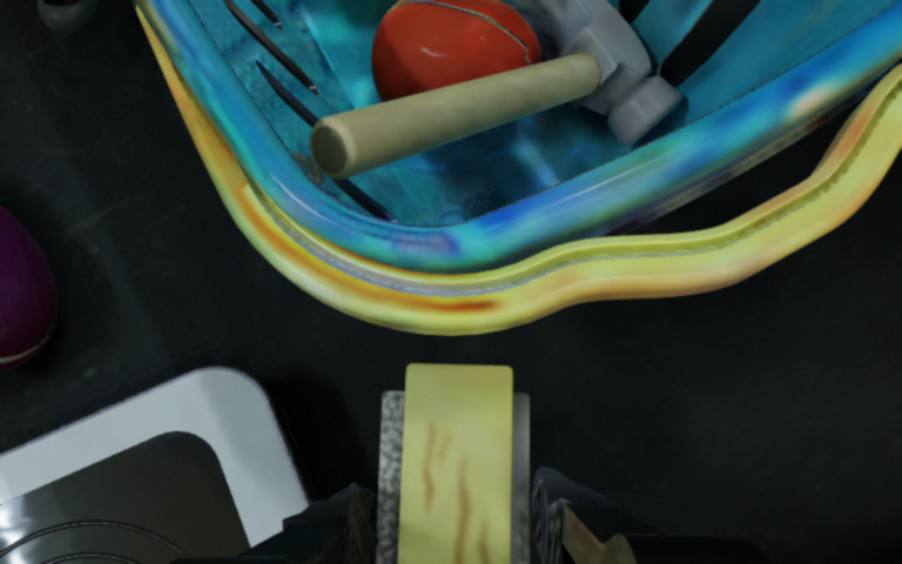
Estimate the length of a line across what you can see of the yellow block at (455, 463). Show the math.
True span ≈ 2.5 cm
Edge pixels: (401, 463), (511, 465)
Span in the image = √((511 - 401)² + (465 - 463)²) = 110 px
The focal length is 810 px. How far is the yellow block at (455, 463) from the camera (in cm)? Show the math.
Depth = focal length · true span / span in the image = 810 · 2.5 / 110 = 18.4 cm
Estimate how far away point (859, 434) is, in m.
0.275
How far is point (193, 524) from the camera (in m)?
0.237
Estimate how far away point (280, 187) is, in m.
0.160
